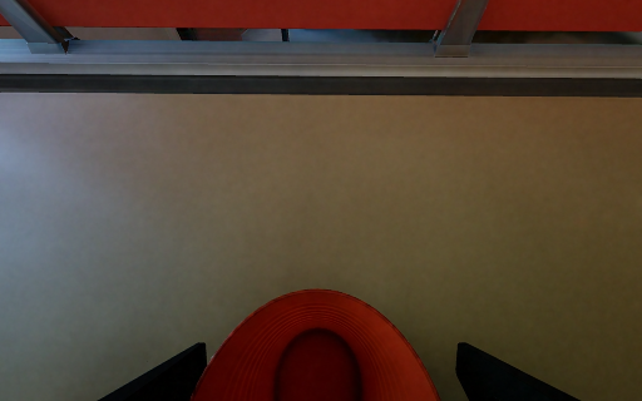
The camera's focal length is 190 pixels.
Input: Report the point-to-point distance between the spot at pixel (x=641, y=144) and the spot at pixel (x=208, y=167). (in centimeters) Round it. Number only.
Output: 58
Input: Range to the spot at pixel (x=641, y=144), in centimeters? Round it. Number only.
Output: 26
Input: Which is the more faraway one, the spot at pixel (x=233, y=55) or the spot at pixel (x=208, y=167)?
Output: spot at pixel (x=233, y=55)
